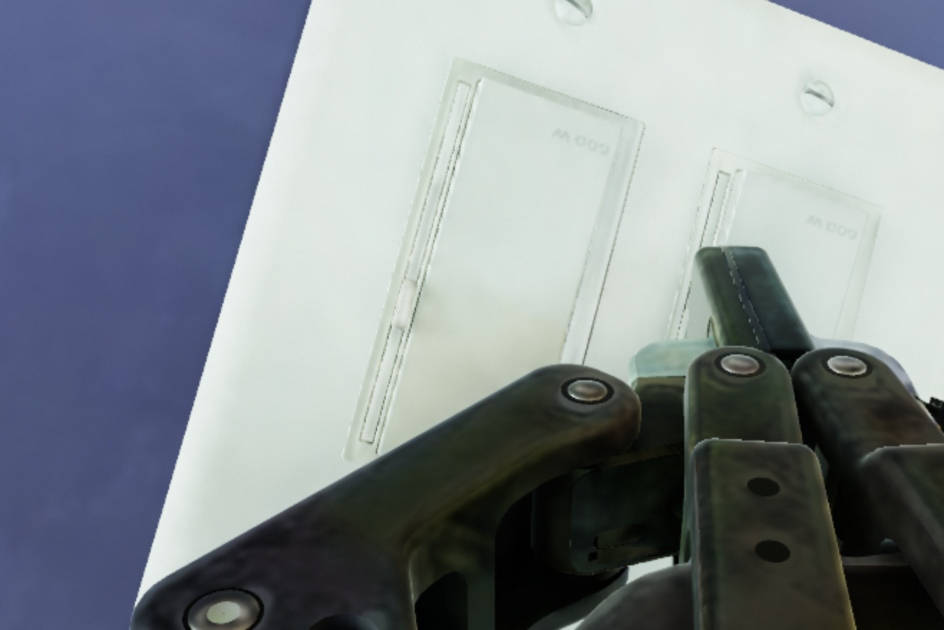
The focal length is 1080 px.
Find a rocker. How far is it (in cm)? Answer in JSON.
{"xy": [540, 253], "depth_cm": 17.4}
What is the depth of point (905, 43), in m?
0.204
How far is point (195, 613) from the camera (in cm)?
8.5
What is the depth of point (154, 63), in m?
0.166
